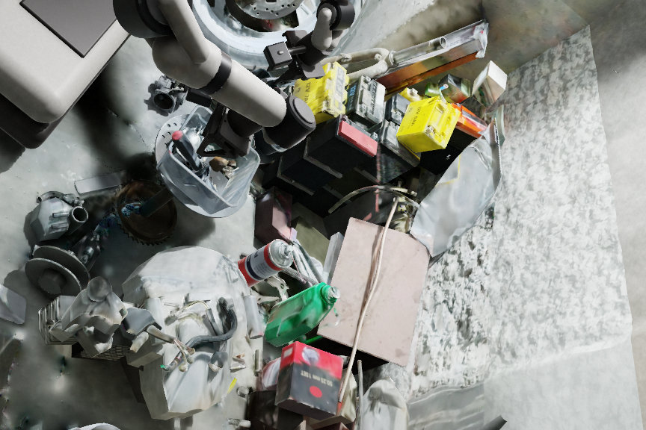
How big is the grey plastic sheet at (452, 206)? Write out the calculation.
True size: about 28.6 cm
Edge pixels: (422, 244), (499, 147)
Size in pixels = sqrt((499 - 422)^2 + (244 - 147)^2) = 124 px
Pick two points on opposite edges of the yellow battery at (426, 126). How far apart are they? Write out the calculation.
True size: about 16.7 cm
Edge pixels: (415, 152), (446, 84)
Size in pixels = sqrt((446 - 415)^2 + (152 - 84)^2) = 75 px
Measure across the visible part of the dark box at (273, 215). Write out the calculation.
True size: about 8.7 cm
Edge pixels: (254, 216), (290, 215)
Size in pixels = sqrt((290 - 254)^2 + (216 - 215)^2) = 36 px
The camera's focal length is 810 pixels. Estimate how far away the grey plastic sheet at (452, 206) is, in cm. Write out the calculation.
Depth = focal length * true size / size in pixels = 810 * 28.6 / 124 = 186.8 cm
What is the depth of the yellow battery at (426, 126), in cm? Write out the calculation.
Depth = focal length * true size / size in pixels = 810 * 16.7 / 75 = 180.4 cm
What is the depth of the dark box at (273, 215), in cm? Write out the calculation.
Depth = focal length * true size / size in pixels = 810 * 8.7 / 36 = 195.7 cm
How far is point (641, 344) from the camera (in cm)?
135.6
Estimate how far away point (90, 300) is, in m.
1.30
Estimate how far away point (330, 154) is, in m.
1.82
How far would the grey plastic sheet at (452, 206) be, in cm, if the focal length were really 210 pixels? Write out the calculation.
Depth = focal length * true size / size in pixels = 210 * 28.6 / 124 = 48.4 cm
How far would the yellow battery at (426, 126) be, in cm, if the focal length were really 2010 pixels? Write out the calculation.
Depth = focal length * true size / size in pixels = 2010 * 16.7 / 75 = 447.6 cm
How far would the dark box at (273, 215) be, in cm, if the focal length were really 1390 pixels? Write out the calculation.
Depth = focal length * true size / size in pixels = 1390 * 8.7 / 36 = 335.9 cm
